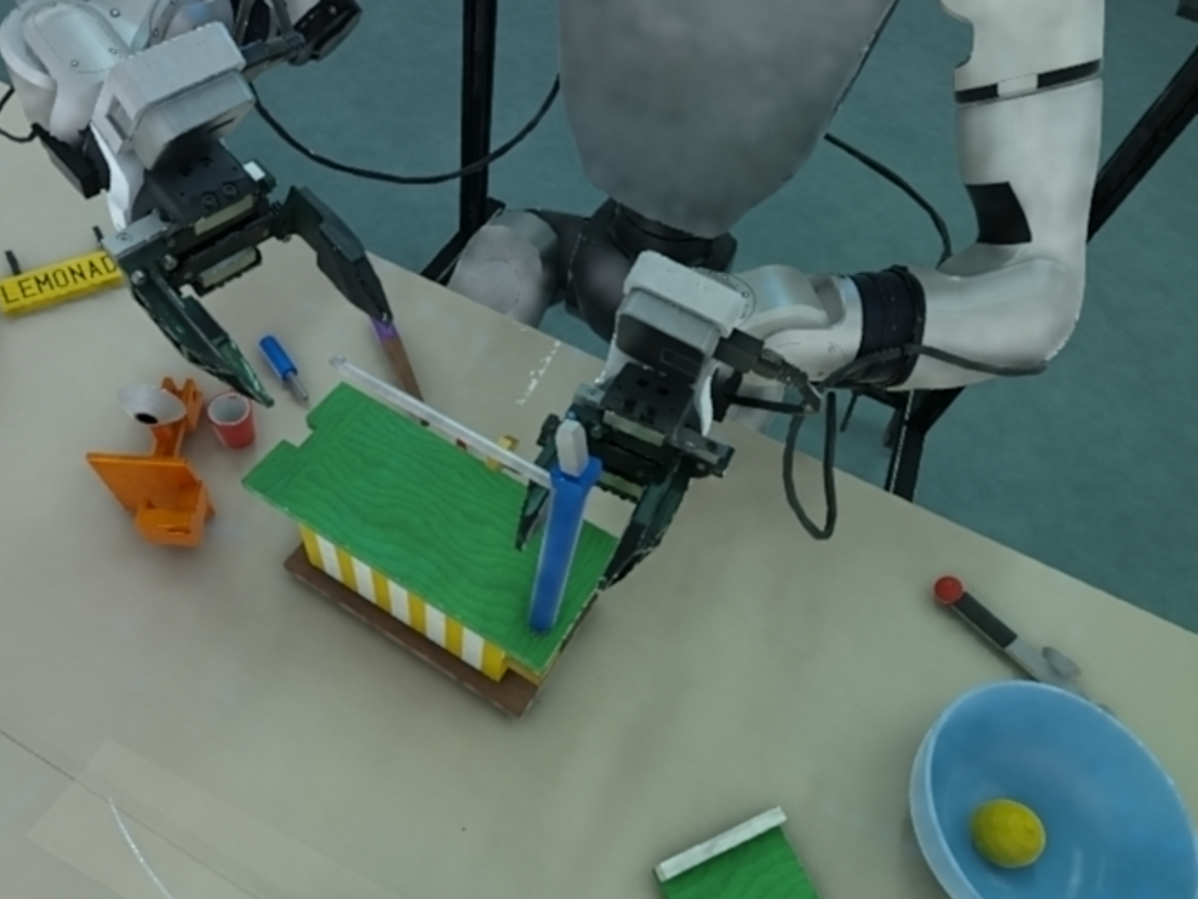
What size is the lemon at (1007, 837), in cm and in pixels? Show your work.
Actual size ~ 3.3 cm
Edges: (1007, 799), (1007, 867)
Apparent size = 867 - 799 = 68 px
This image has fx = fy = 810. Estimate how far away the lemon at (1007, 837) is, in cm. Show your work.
Depth = focal length * actual size / apparent size = 810 * 3.3 / 68 = 39.3 cm
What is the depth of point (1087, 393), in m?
1.69
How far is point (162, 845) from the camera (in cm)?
39.6
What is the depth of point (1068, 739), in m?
0.43
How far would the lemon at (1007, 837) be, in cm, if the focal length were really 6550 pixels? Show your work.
Depth = focal length * actual size / apparent size = 6550 * 3.3 / 68 = 317.9 cm
